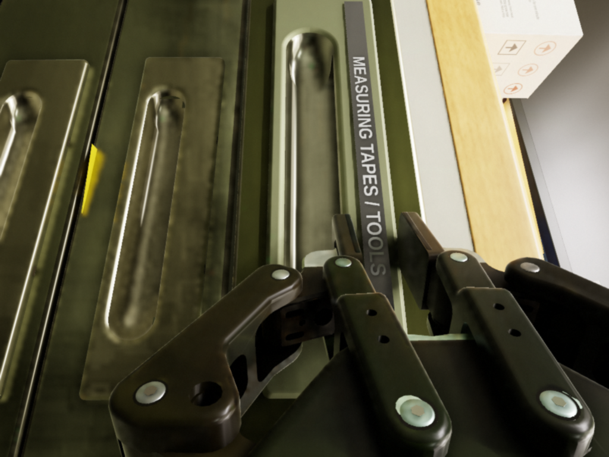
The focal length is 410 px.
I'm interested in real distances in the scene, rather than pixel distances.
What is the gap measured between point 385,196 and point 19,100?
23.8cm

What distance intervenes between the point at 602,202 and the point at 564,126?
0.718 ft

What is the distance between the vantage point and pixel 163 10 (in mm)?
286

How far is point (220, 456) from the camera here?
0.07 meters

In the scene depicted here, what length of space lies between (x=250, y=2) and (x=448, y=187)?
0.15 m

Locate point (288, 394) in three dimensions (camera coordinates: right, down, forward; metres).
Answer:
(-0.006, 0.059, 0.144)

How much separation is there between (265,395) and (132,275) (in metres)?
0.11

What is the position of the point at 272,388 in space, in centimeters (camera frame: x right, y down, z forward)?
(-1.1, 5.7, 14.4)

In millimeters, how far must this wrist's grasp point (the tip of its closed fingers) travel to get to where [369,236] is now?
2

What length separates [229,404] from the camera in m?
0.07

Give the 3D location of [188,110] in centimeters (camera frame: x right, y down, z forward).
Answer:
(-7.0, -7.1, 24.5)

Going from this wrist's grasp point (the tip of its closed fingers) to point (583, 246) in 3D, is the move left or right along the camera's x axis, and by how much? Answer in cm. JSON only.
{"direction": "right", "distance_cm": 59.4}

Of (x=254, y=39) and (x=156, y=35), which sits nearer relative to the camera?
(x=254, y=39)

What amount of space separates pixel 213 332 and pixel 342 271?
4.1 cm

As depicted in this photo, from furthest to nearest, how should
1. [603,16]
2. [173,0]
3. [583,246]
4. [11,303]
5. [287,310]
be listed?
1. [603,16]
2. [583,246]
3. [173,0]
4. [11,303]
5. [287,310]

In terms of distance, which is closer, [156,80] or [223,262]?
[223,262]

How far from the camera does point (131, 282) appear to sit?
217 mm

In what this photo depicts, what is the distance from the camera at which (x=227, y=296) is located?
0.10 meters

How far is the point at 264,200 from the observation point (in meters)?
0.18

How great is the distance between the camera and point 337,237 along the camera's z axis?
0.14 meters

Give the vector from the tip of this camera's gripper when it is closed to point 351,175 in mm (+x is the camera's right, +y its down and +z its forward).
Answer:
(-7, -25, 14)

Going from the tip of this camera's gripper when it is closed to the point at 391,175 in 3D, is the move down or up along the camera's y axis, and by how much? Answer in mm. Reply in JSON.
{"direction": "up", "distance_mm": 26}

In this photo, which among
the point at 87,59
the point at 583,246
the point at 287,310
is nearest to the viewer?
the point at 287,310

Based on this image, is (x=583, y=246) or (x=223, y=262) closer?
(x=223, y=262)

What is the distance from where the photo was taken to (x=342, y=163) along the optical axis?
18.3cm

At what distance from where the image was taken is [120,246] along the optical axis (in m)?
0.21

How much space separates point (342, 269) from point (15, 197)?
202 millimetres
